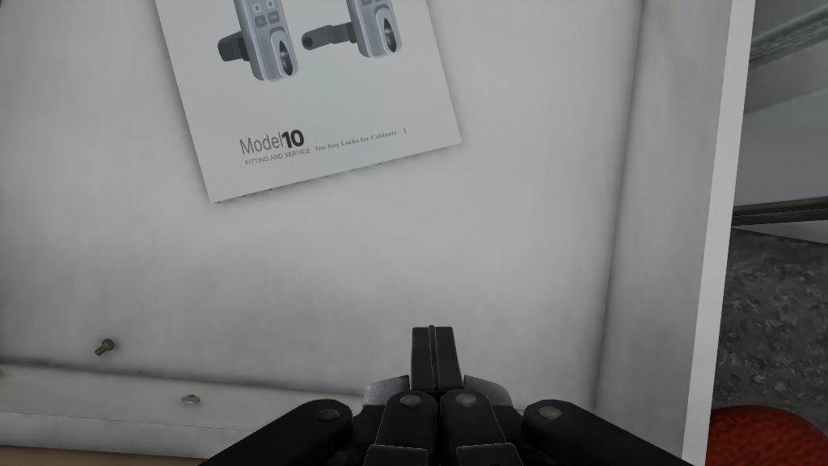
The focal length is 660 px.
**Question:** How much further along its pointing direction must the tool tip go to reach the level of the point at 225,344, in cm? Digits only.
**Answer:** 15.6

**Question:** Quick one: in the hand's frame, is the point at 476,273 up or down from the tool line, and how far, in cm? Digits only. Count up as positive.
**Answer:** -5.3

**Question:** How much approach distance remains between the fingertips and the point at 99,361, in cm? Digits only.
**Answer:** 14.0

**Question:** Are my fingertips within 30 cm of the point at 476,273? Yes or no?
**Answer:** Yes.

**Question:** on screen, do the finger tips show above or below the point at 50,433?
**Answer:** Above.

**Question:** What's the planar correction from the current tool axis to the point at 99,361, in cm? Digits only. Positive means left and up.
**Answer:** (17.5, -8.1)

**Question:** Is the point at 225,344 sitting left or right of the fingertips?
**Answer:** left

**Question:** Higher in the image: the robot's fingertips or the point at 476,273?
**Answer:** The point at 476,273.

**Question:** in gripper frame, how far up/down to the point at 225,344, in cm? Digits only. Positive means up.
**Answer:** -7.8

